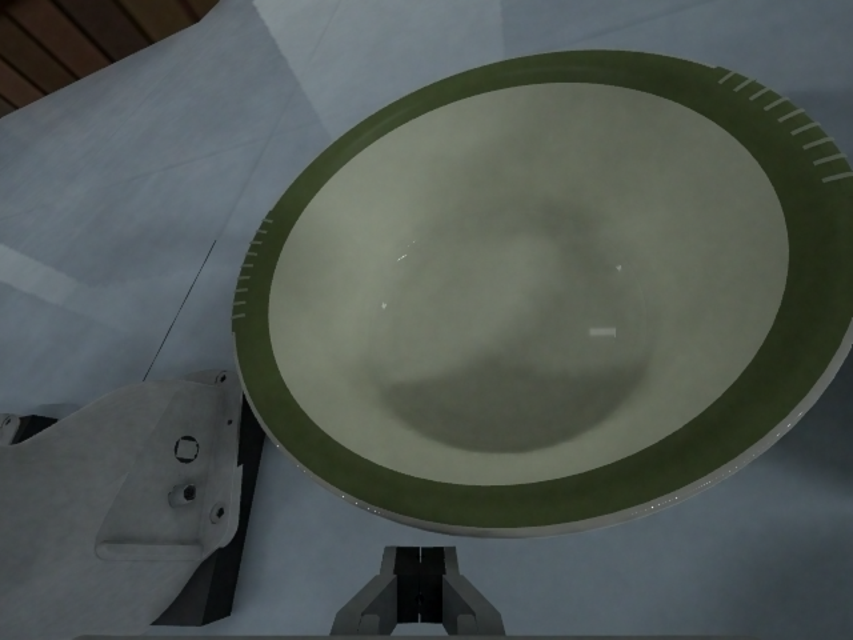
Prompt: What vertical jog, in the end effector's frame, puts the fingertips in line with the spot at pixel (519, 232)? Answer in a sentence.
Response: The gripper should go 7.9 inches up.

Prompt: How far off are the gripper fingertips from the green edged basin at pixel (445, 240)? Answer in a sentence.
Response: I'd put it at 12.4 inches.

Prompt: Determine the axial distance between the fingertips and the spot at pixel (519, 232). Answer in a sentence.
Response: That'd be 8.5 inches.

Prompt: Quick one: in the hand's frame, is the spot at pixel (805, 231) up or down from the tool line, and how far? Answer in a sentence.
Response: That's 5.6 inches up, gripper frame.

